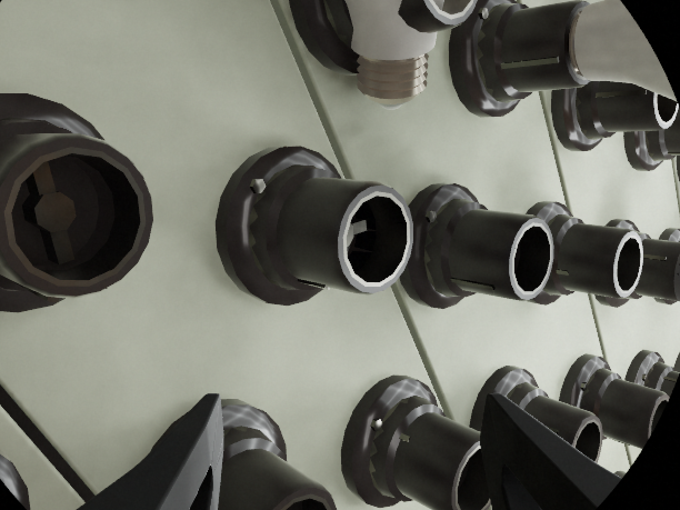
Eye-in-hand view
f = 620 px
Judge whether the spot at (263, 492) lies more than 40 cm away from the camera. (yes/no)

No

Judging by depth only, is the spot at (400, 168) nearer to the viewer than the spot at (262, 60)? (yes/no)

No

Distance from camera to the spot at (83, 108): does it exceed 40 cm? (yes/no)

No

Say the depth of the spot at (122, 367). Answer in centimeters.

Around 20.0 cm

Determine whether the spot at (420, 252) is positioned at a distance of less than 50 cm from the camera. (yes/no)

Yes

